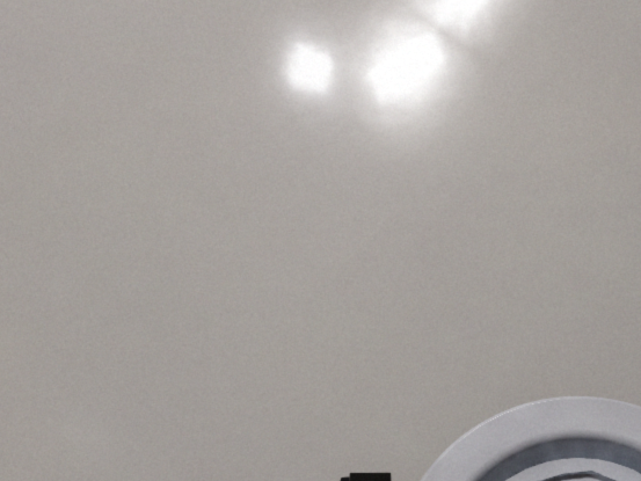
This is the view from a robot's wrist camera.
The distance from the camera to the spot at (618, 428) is 127 mm.
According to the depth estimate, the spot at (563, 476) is 128 mm from the camera.
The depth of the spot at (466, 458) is 127 mm.
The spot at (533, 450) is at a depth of 128 mm.
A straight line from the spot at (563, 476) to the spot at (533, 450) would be 5 mm long.
